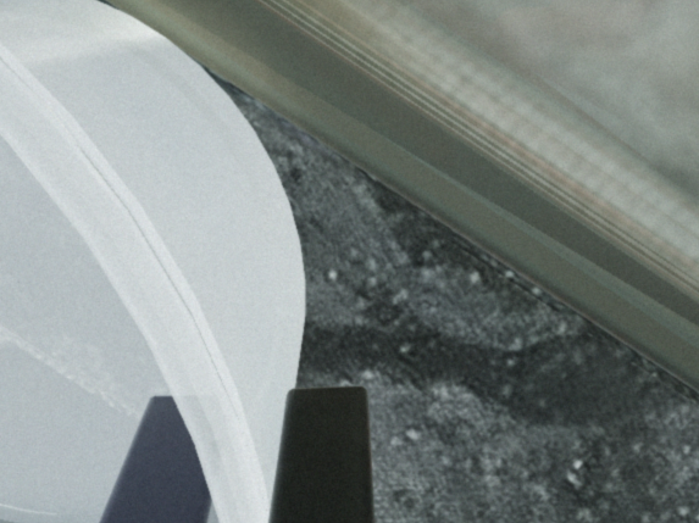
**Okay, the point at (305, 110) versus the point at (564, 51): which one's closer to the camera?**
the point at (305, 110)

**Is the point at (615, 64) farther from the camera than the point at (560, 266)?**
yep

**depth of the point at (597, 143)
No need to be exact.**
0.36m

